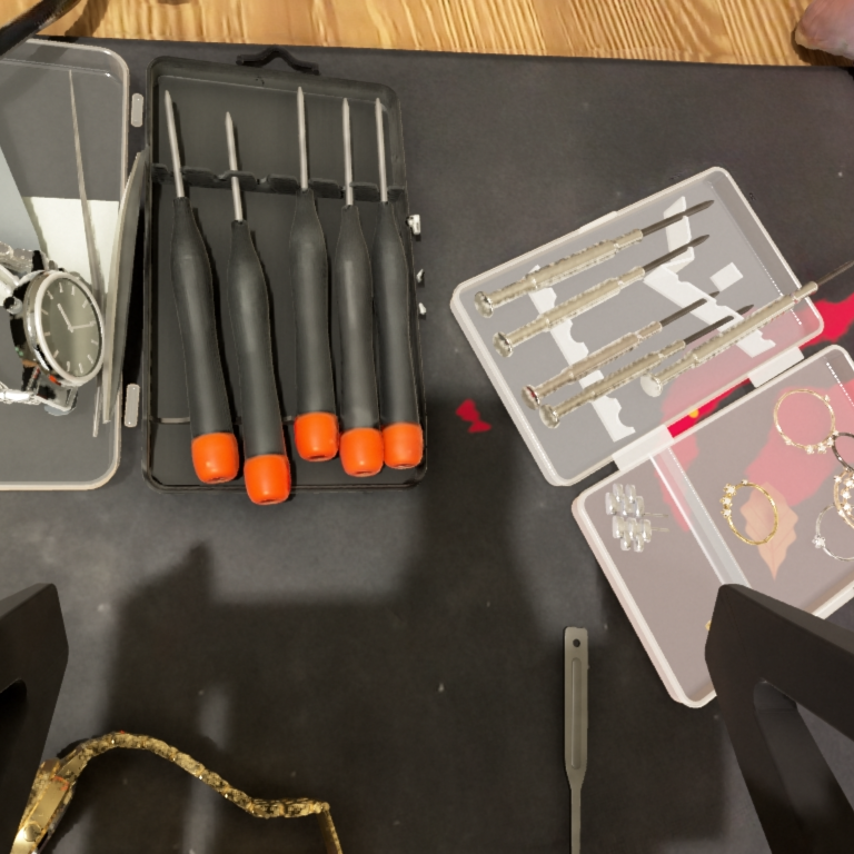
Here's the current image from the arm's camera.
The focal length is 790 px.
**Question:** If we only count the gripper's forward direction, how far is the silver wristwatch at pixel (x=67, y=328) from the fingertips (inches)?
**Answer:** 3.2in.

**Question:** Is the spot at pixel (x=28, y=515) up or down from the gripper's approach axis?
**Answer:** Down.

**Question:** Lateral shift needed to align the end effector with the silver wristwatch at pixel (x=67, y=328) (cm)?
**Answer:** Left: 7.3cm.

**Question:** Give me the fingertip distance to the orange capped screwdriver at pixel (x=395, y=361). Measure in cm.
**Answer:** 10.3cm.

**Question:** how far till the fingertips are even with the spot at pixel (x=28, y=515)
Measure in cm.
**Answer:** 6.6cm.

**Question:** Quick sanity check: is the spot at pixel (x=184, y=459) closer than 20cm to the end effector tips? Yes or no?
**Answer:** Yes.

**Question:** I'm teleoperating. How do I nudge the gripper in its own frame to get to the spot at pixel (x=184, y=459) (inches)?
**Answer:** Left: 1.9in, down: 0.6in, forward: 3.2in.

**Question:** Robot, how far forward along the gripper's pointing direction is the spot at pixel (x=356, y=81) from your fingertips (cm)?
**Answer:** 16.3cm.

